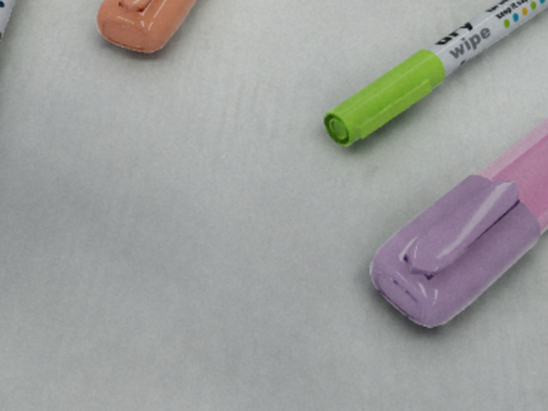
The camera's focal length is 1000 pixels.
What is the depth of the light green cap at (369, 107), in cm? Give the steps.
Physical span: about 4.4 cm
Opposite edges: (329, 135), (440, 60)
Apparent span = sqrt((440 - 329)^2 + (135 - 60)^2) = 134 px
Distance = focal length * physical span / apparent span = 1000 * 4.4 / 134 = 32.8 cm
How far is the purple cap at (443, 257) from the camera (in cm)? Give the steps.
Physical span: about 4.6 cm
Opposite edges: (392, 303), (518, 192)
Apparent span = sqrt((518 - 392)^2 + (303 - 192)^2) = 168 px
Distance = focal length * physical span / apparent span = 1000 * 4.6 / 168 = 27.4 cm
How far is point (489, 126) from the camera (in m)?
0.314
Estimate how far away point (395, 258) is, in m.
0.262
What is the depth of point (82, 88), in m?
0.327
